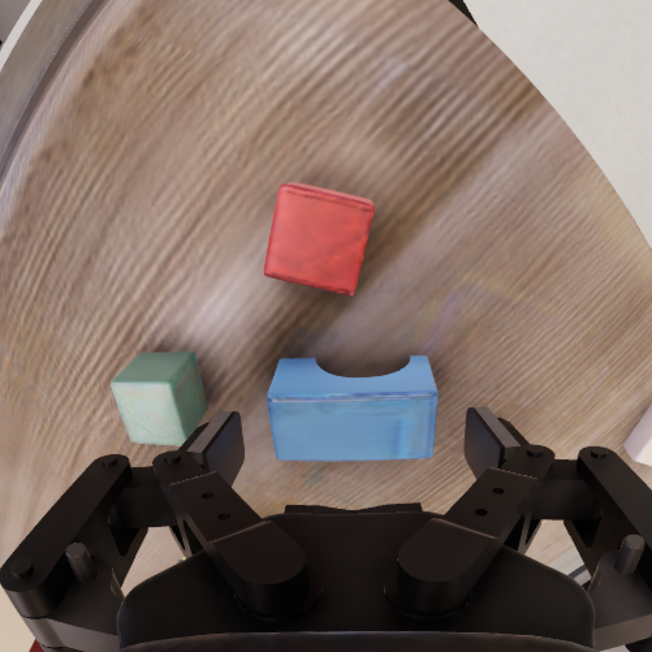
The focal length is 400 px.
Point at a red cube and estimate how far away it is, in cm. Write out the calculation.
Location: (312, 236)
Edges: (306, 286), (328, 190)
Size in the image = √((328 - 306)² + (286 - 190)²) = 98 px
Real size ≈ 3.0 cm
Depth = focal length × real size / size in the image = 400 × 3.0 / 98 = 12.2 cm
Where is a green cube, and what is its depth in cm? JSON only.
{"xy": [145, 385], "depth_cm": 13.3}
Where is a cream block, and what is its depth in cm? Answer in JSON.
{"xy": [650, 430], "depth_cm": 17.1}
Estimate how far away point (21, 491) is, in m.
0.20
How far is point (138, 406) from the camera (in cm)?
13.7
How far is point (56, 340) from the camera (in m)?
0.16
